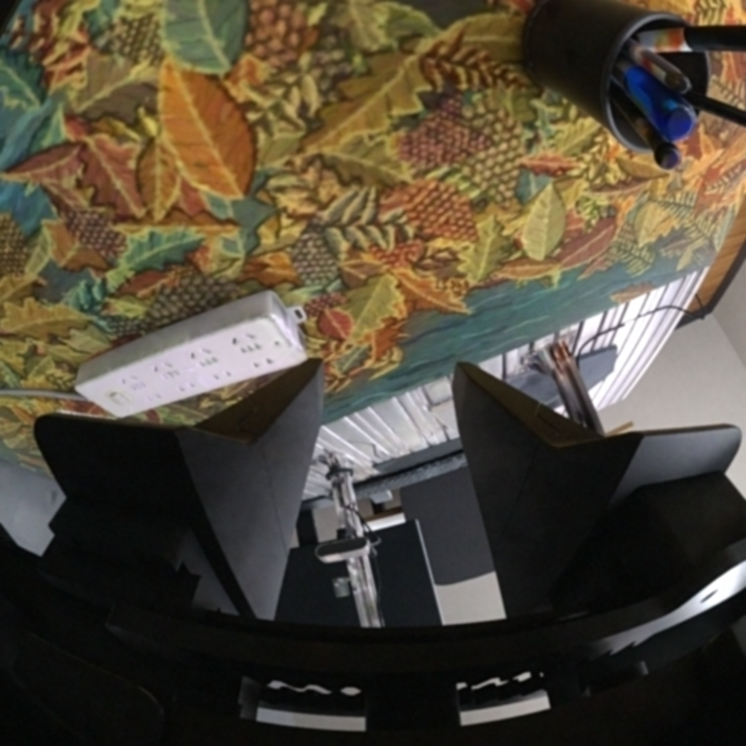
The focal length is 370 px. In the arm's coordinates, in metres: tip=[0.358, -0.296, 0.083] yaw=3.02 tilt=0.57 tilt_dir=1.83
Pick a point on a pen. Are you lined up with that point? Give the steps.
Pen: pixel (651, 66)
Spot straight below the gripper: (323, 149)
Gap right in the image ≈ 0.109 m
Gap up in the image ≈ 0.095 m
Image right, in the arm's axes = (cos(yaw), sin(yaw)) = (cos(3.02), sin(3.02)) = (-0.993, 0.121)
Image up, in the arm's axes = (-sin(yaw), cos(yaw)) = (-0.121, -0.993)
Move = gap right × image right + gap up × image up = 0.109 × (-0.993, 0.121) + 0.095 × (-0.121, -0.993) = (-0.120, -0.081) m
Goal = tip + move = (0.358, -0.296) + (-0.120, -0.081) = (0.238, -0.377) m
Length of the move = √((-0.120)² + (-0.081)²) = 0.145 m
Lined up (within 0.02 m)? 0.145 ≥ 0.02, so no
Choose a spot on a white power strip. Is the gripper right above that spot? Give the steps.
White power strip: pixel (113, 382)
Spot straight below the gripper: (323, 149)
Gap right in the image ≈ -0.220 m
Gap up in the image ≈ -0.160 m
Image right, in the arm's axes = (cos(yaw), sin(yaw)) = (cos(3.02), sin(3.02)) = (-0.993, 0.121)
Image up, in the arm's axes = (-sin(yaw), cos(yaw)) = (-0.121, -0.993)
Move = gap right × image right + gap up × image up = -0.220 × (-0.993, 0.121) + (-0.160) × (-0.121, -0.993) = (0.238, 0.132) m
Goal = tip + move = (0.358, -0.296) + (0.238, 0.132) = (0.596, -0.164) m
Length of the move = √(0.238² + 0.132²) = 0.272 m
Lined up (within 0.02 m)? 0.272 ≥ 0.02, so no
